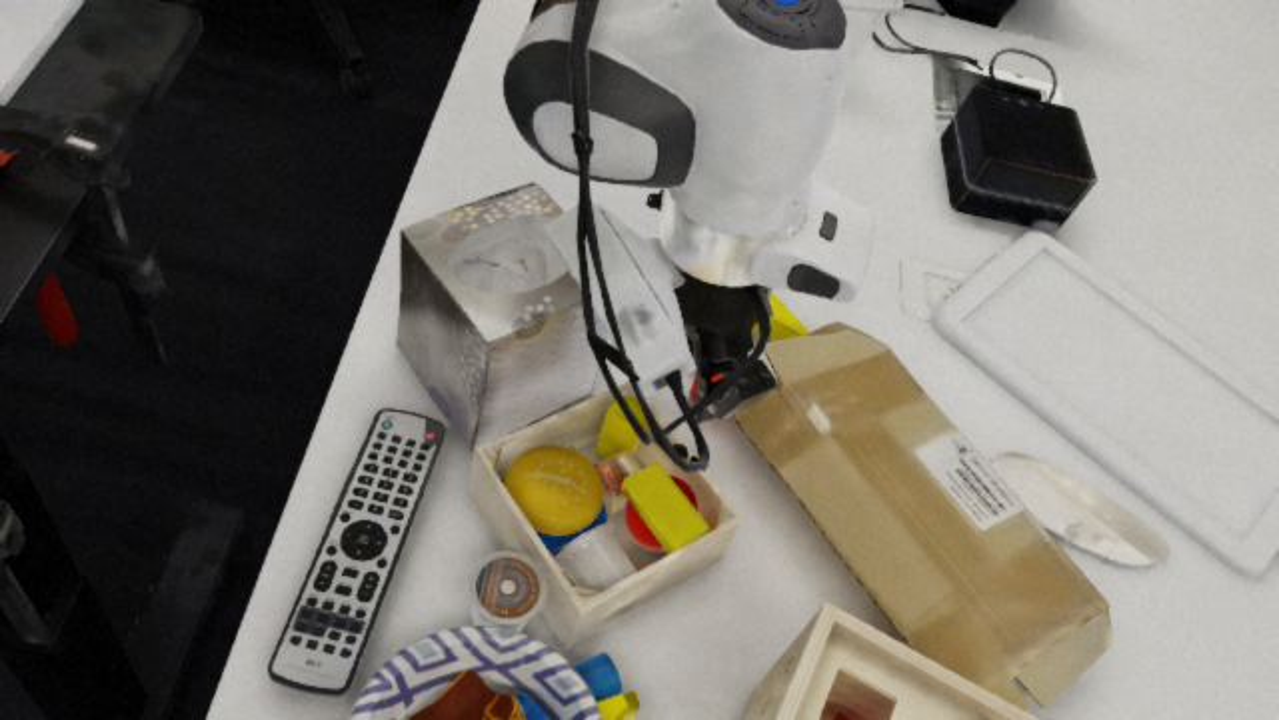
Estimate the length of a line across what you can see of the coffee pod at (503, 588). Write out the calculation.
Actual size: about 4.7 cm
Edges: (470, 584), (545, 595)
Size in the image = sqrt((545 - 470)^2 + (595 - 584)^2) = 76 px
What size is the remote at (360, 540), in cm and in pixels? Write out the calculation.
Actual size: about 20.5 cm
Edges: (303, 693), (409, 412)
Size in the image = sqrt((409 - 303)^2 + (693 - 412)^2) = 300 px
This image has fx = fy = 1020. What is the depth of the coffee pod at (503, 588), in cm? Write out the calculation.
Distance from the camera = focal length * actual size / size in the image = 1020 * 4.7 / 76 = 63.1 cm
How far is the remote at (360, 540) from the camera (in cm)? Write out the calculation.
Distance from the camera = focal length * actual size / size in the image = 1020 * 20.5 / 300 = 69.7 cm
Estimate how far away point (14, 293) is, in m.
0.578
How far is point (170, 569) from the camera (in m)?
1.326
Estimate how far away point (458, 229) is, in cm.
69.8
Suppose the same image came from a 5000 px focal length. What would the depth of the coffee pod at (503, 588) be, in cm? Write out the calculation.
Distance from the camera = focal length * actual size / size in the image = 5000 * 4.7 / 76 = 309.2 cm
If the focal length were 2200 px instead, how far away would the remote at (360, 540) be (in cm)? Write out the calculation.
Distance from the camera = focal length * actual size / size in the image = 2200 * 20.5 / 300 = 150.3 cm
